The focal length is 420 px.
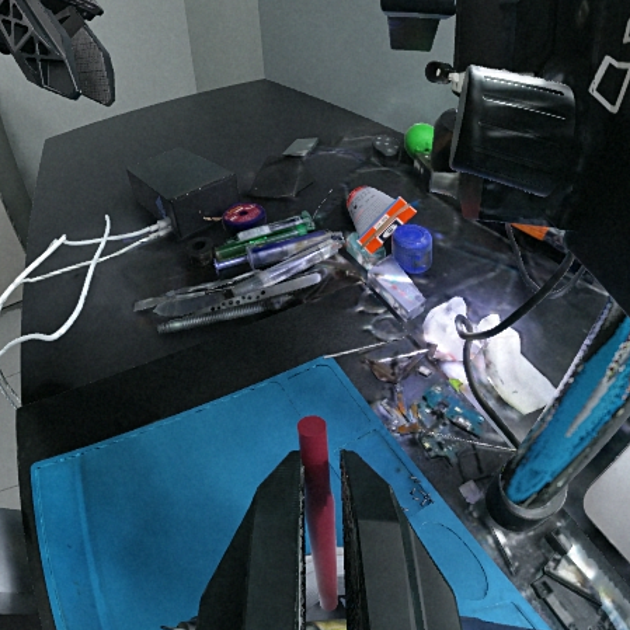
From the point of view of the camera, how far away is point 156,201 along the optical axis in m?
0.449

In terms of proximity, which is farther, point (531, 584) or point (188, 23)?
point (188, 23)

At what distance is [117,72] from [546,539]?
76.65 inches

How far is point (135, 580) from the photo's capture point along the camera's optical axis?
18.6cm

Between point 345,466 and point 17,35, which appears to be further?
point 17,35

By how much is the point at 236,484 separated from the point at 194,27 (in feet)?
5.770

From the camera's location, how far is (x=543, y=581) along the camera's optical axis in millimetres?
170

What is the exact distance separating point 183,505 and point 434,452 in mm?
151

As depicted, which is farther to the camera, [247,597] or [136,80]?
[136,80]

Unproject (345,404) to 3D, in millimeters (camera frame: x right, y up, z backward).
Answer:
(20, -59, -270)

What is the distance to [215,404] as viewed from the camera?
27.2cm

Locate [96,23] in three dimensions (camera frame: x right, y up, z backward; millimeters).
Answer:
(-906, 1160, -1239)

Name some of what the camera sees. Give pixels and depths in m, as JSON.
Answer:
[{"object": "upright pole", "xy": [595, 407], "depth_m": 0.127}, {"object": "black power adapter", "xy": [202, 183], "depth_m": 0.440}, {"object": "teal circuit board", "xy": [467, 418], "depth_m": 0.252}, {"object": "tweezers", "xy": [472, 625], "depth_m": 0.097}, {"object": "dark red rod", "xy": [322, 493], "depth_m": 0.092}]

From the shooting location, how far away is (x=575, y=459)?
146 mm

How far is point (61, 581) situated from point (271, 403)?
0.180m

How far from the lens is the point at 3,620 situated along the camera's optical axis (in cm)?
33.3

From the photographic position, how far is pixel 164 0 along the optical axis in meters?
1.319

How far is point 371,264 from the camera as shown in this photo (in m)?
0.387
